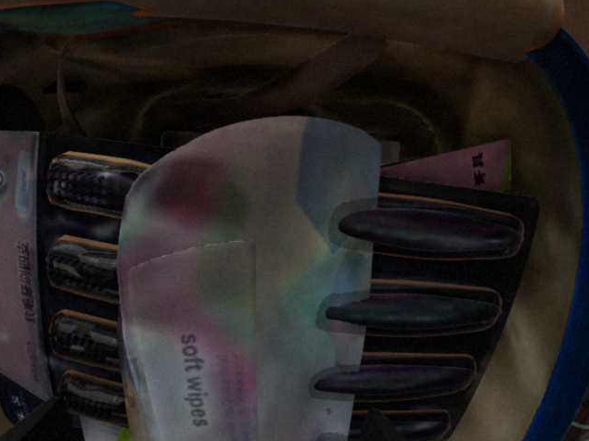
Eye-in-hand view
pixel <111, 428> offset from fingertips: left 6.1cm, down 7.5cm and forward 3.6cm
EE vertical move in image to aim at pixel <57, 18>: up
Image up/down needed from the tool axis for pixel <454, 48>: up
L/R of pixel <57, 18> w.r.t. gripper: left
